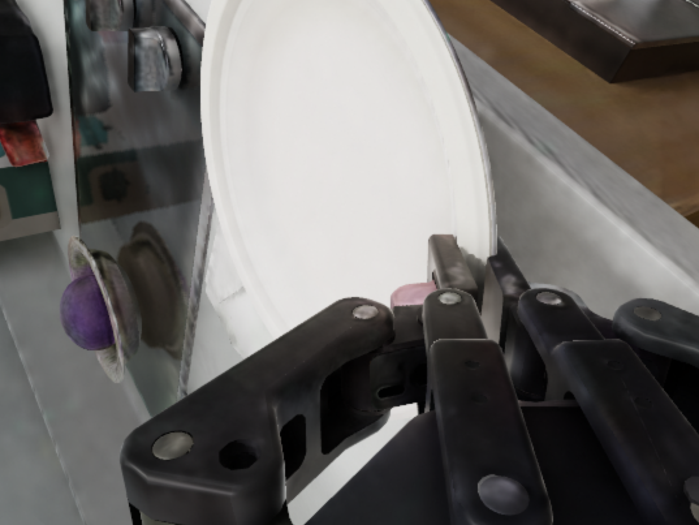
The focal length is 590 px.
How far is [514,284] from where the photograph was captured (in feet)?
0.445

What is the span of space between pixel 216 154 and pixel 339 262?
8.6cm

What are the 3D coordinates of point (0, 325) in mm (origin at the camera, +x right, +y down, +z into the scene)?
(-479, 86, 815)

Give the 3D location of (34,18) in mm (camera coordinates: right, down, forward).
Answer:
(-361, -279, 678)

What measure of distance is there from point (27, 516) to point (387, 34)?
2.310 ft

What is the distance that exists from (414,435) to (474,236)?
0.072 m

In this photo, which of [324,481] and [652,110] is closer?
[652,110]

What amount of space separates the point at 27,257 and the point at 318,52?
0.829 meters

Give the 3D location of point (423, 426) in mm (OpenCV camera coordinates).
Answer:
(12, 26, 92)

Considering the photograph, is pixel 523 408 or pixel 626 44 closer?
pixel 523 408

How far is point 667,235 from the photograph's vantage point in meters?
0.176

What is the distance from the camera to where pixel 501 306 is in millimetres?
134

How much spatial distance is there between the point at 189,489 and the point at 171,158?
0.389 meters

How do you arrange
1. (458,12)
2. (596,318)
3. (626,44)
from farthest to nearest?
(458,12), (626,44), (596,318)

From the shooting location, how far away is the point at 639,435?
81 mm

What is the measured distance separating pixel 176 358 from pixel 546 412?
1.656 feet

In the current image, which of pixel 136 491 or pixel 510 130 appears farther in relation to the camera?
pixel 510 130

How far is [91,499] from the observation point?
2.224ft

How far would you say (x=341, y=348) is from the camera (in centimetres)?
10.9

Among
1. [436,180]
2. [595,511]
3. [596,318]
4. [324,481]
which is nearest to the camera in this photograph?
[595,511]

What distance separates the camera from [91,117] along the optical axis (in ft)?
1.891

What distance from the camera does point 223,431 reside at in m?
0.086

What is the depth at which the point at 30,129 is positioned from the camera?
76.7 centimetres
